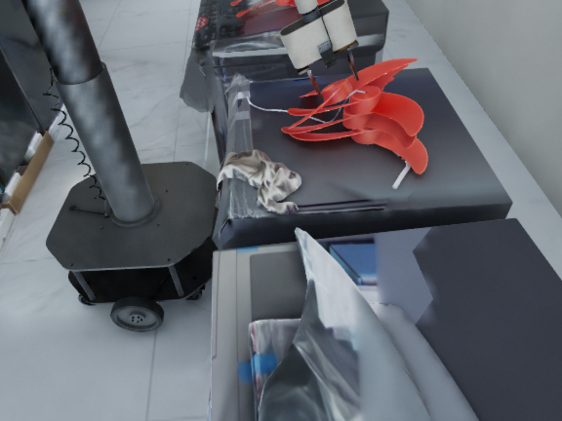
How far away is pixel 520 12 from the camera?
2220mm

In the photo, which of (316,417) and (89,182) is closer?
(316,417)

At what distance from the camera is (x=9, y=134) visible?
218.8cm

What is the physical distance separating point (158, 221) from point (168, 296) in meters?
0.288

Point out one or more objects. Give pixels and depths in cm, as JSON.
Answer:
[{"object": "beige cloth", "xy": [256, 166], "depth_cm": 95.9}, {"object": "red fan blade", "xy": [344, 86], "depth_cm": 99.4}]

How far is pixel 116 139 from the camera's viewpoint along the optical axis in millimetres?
1323

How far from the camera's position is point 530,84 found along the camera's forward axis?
85.53 inches

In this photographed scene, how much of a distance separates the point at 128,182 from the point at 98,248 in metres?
0.270

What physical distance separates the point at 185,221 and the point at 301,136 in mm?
711

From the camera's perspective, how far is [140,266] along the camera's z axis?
1.413 m

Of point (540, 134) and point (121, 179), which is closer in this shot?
point (121, 179)

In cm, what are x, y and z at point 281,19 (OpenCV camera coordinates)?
(0.0, -58.8, 129.2)

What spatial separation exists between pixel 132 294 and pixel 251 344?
3.544ft

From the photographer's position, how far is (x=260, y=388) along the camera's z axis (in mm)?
594

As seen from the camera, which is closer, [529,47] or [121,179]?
[121,179]

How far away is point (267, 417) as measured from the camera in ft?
1.782

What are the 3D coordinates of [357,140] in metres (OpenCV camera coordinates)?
(0.183, -0.168, 1.020)

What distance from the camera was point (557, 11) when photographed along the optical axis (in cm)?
194.0
